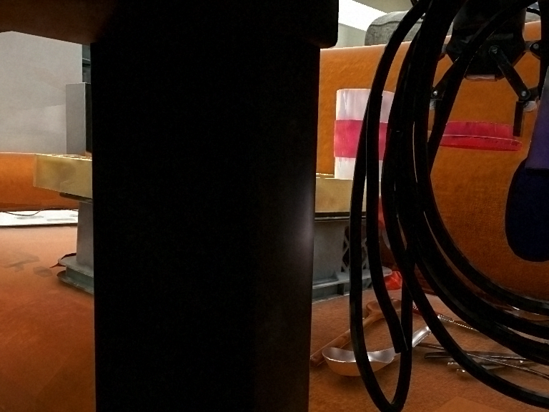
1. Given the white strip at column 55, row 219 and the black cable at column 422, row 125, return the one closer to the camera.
The black cable.
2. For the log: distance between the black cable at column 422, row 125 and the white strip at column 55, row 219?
112.8 centimetres.
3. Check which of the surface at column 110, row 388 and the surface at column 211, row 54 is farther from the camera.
The surface at column 110, row 388.
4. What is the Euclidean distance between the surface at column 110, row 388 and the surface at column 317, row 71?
15.4 centimetres.
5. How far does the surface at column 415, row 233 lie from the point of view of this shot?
24.3 centimetres.
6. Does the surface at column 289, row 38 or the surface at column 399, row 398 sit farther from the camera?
The surface at column 399, row 398.
